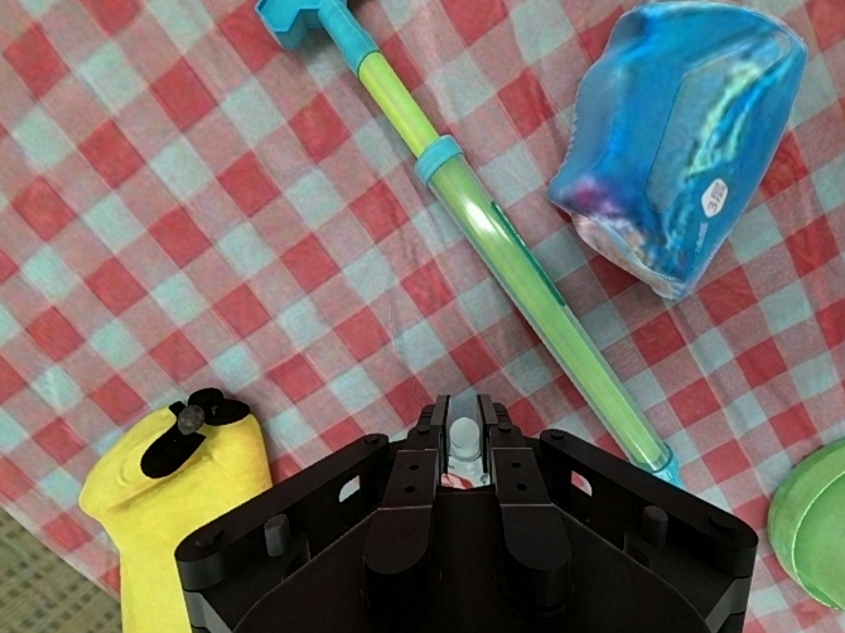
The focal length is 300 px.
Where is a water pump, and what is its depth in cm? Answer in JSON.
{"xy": [539, 301], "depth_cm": 18.4}
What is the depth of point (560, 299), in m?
0.188
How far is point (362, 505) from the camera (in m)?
0.103
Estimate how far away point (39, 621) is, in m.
0.377
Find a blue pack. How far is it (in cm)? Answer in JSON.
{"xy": [719, 102], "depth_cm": 14.8}
